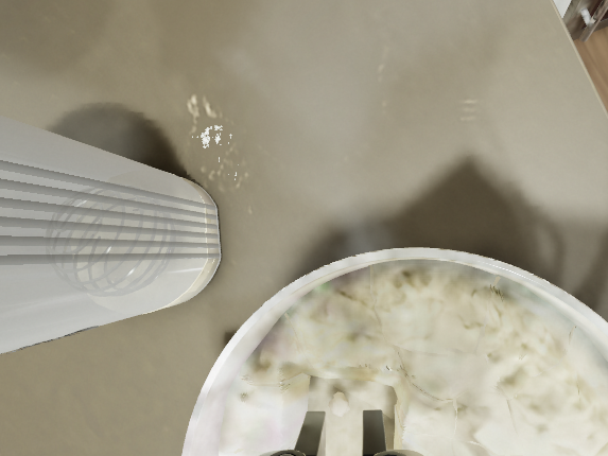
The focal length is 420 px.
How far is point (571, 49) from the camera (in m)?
0.201
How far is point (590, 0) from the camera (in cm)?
89.1
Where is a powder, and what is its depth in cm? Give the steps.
Pixel: (499, 436)
Edge pixels: (455, 425), (512, 423)
Apparent size = √((512 − 455)² + (425 − 423)²) = 57 px
Actual size ≈ 2.0 cm
Distance = focal length × actual size / apparent size = 420 × 2.0 / 57 = 14.7 cm
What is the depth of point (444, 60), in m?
0.213
